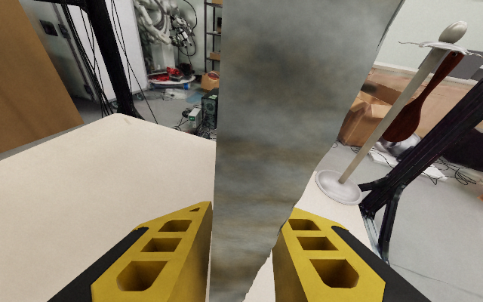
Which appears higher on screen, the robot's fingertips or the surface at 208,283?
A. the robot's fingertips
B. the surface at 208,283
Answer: A
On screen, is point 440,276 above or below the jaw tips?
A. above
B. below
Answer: B
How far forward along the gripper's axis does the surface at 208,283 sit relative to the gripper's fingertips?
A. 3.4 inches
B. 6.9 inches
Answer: A
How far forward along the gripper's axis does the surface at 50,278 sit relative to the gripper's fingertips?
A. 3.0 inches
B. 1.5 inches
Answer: A
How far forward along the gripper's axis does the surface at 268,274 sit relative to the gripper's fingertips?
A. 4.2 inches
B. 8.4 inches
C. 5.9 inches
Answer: A
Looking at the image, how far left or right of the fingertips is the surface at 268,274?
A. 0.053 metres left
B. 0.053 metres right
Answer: B
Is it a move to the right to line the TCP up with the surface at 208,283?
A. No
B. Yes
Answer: A
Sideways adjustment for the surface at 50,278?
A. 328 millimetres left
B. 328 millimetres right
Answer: A
